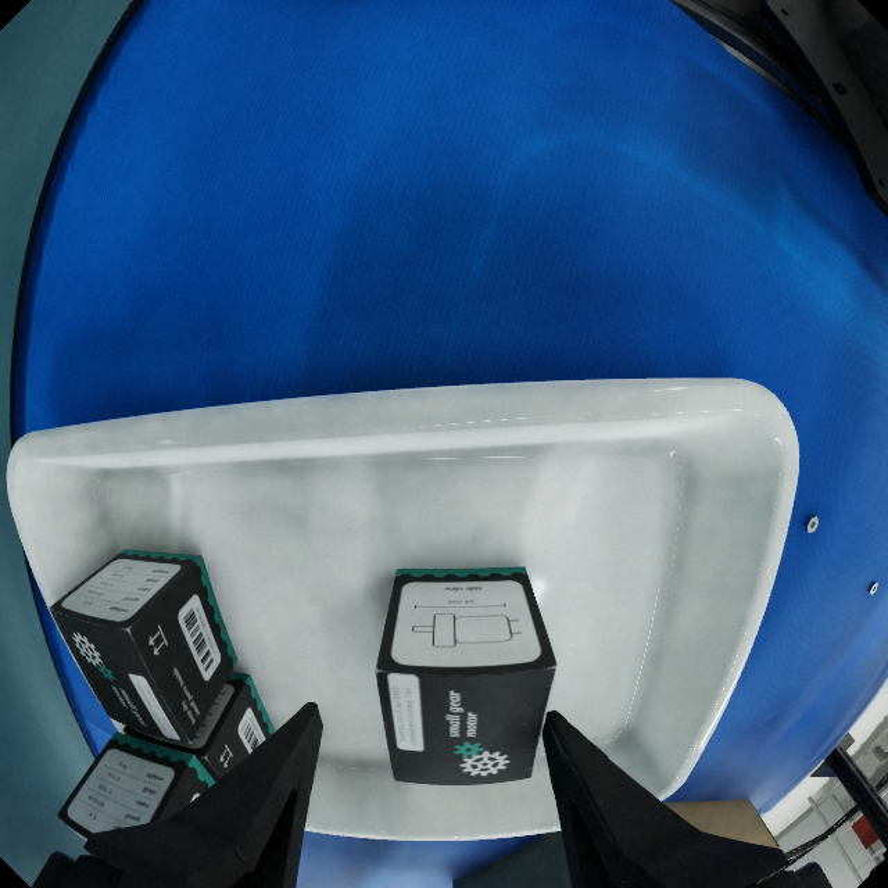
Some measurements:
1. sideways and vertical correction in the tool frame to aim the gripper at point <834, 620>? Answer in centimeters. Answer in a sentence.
Shift 25.3 centimeters right and 4.0 centimeters down.
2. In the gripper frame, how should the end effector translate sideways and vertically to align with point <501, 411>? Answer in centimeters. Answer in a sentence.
Move 1.7 centimeters right and 9.3 centimeters up.
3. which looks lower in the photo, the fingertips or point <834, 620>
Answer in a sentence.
In the photo, the fingertips appear lower than point <834, 620>.
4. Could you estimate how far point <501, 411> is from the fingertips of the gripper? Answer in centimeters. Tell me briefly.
Looks like 9.5 centimeters.
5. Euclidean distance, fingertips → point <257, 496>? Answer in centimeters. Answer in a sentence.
I estimate 10.1 centimeters.
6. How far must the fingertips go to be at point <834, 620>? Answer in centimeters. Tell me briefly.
About 26.3 centimeters straight-line.
